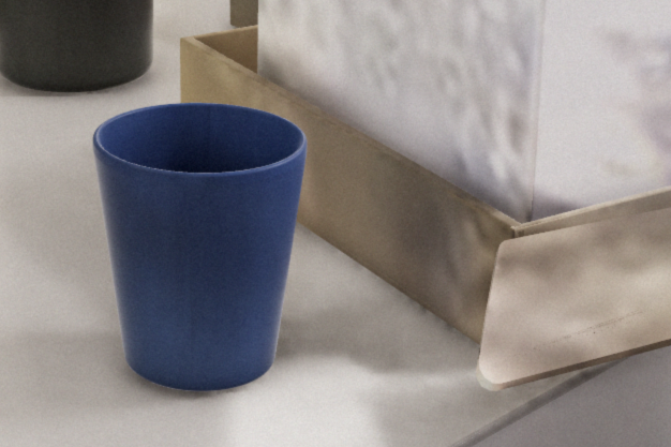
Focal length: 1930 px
**Question:** Jaw opening for the blue cup (cm)?
**Answer:** Around 6.1 cm, I'd say.

**Question:** Give me a length estimate for the blue cup. Use cm.
**Answer:** It measures roughly 10.0 cm.

